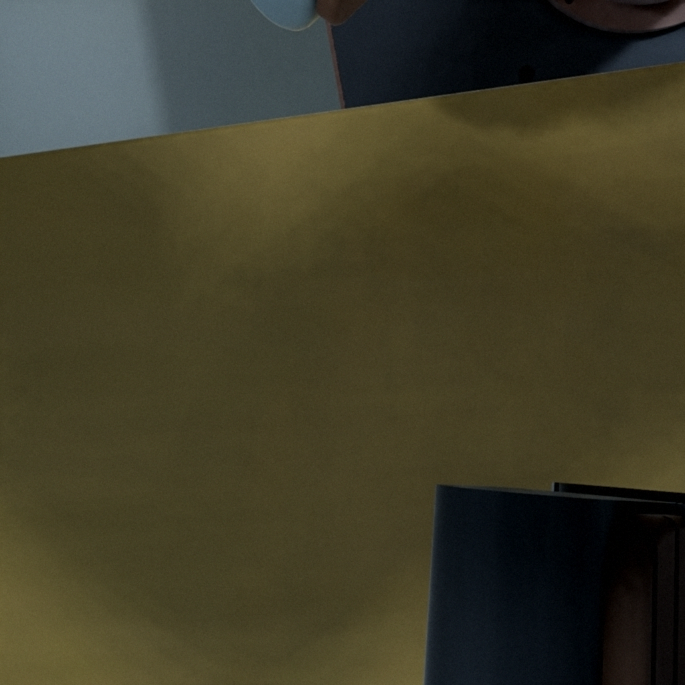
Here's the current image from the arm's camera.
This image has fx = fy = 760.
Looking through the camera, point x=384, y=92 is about 577 millimeters away.
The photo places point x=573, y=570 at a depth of 45 millimeters.
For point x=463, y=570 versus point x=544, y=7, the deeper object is point x=544, y=7.
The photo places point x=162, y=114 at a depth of 866 millimeters.
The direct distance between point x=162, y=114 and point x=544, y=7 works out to 469 millimeters.
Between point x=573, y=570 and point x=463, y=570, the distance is 6 millimeters.
